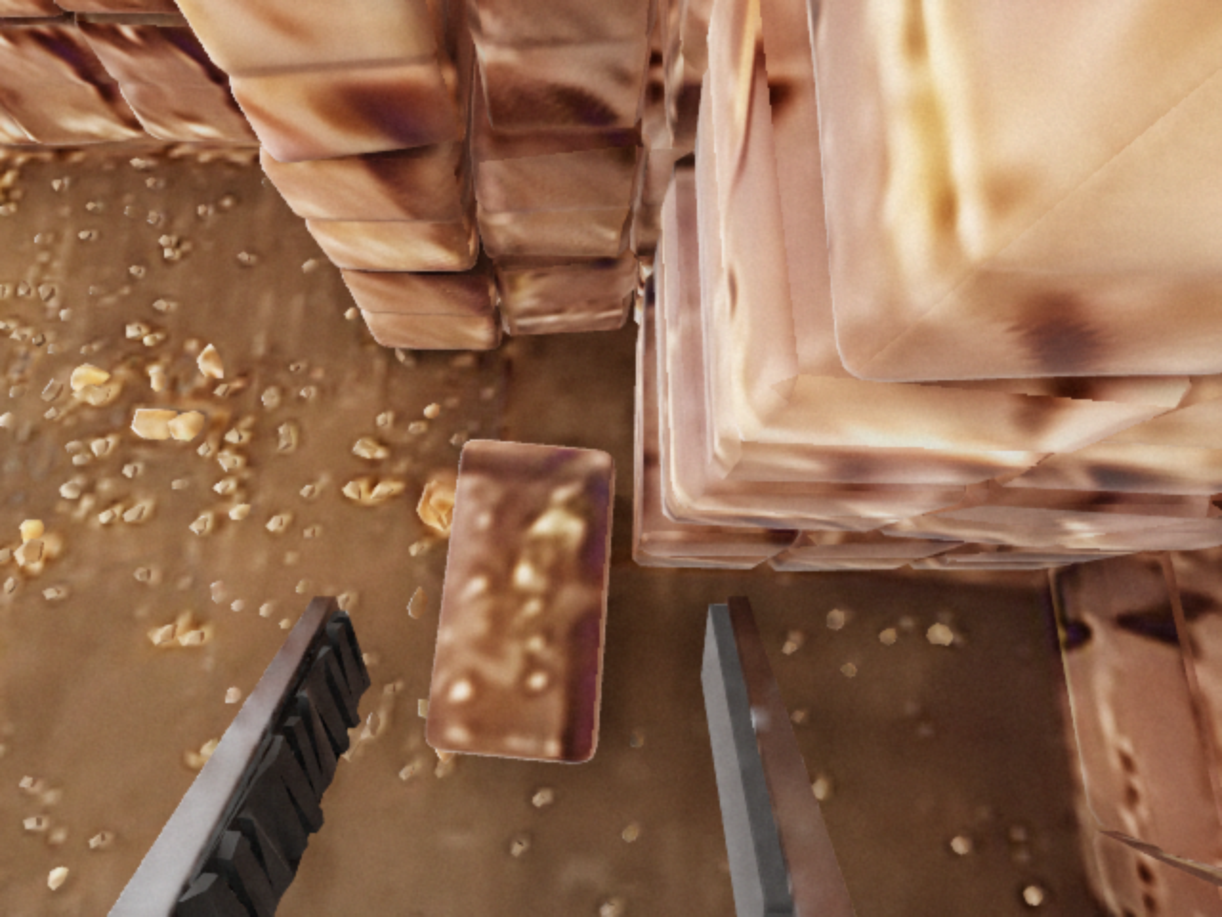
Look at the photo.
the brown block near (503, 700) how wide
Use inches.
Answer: 1.1 inches.
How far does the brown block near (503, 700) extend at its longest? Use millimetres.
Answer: 53 millimetres.
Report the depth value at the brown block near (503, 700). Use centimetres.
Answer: 10.6 centimetres.
